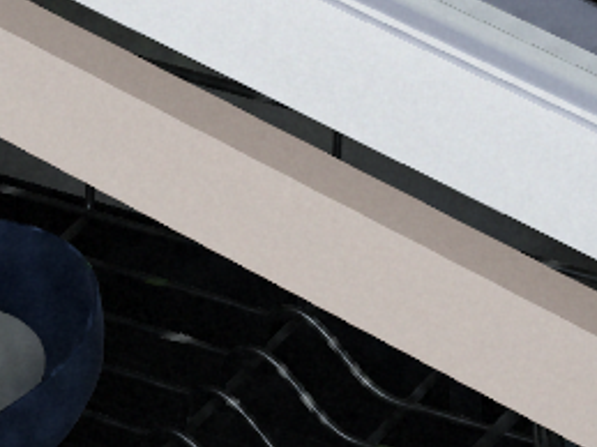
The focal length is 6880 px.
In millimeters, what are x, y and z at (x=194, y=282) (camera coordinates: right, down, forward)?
(-41, 23, 2711)

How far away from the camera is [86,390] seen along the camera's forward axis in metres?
2.499

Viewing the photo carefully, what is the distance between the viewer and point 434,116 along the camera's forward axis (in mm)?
1531

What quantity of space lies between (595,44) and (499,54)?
0.032 metres

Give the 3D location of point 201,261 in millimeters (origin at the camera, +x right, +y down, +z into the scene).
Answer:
(-38, 15, 2708)

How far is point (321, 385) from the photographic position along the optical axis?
2.665 m

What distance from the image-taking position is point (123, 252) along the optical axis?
8.942 ft

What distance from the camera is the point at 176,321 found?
8.876 ft

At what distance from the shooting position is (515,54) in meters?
1.516

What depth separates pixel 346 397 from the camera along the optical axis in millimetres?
2658

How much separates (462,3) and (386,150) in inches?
1.50

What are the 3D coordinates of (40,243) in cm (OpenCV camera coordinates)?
(-9.7, 0.7, 257.1)

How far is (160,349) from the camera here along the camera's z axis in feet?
8.825

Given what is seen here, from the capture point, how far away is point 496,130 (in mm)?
1517
